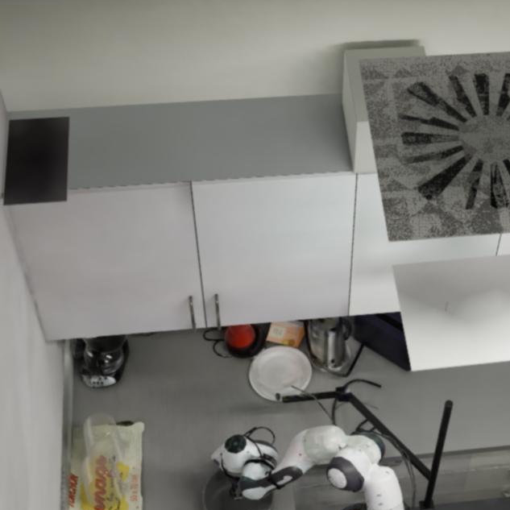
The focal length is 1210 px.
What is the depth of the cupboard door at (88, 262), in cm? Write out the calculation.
Real size ≈ 51.9 cm
Edges: (26, 267), (198, 256)
Size in pixels = √((198 − 26)² + (267 − 256)²) = 172 px
Distance = focal length × real size / size in pixels = 1210 × 51.9 / 172 = 365.1 cm
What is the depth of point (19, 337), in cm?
357.4
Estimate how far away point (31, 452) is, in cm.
362.3
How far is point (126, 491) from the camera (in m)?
4.257
